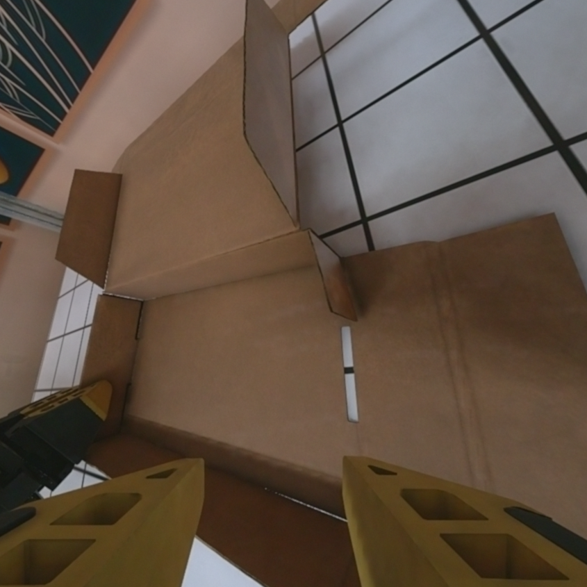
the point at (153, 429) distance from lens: 24.2 cm.
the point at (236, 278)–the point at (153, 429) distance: 18.2 cm.
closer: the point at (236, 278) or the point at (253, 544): The point at (253, 544).
